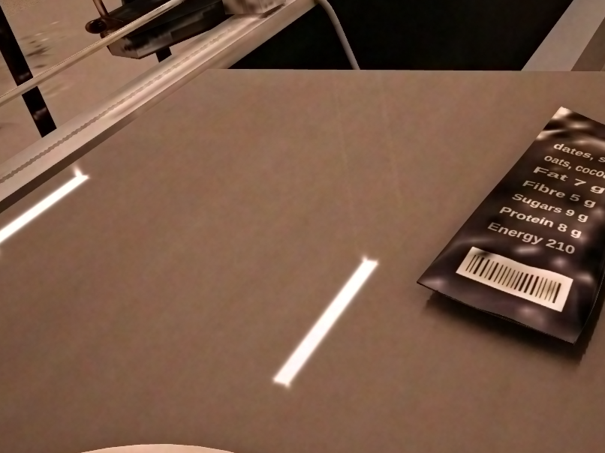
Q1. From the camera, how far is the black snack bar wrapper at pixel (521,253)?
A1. Approximately 24.1 cm

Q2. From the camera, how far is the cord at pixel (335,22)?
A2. Approximately 92.0 cm

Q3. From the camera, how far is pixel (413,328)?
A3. Approximately 24.1 cm

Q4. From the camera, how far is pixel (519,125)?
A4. Approximately 34.1 cm

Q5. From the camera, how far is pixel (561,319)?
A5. Approximately 21.6 cm

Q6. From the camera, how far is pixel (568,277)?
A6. Approximately 22.6 cm

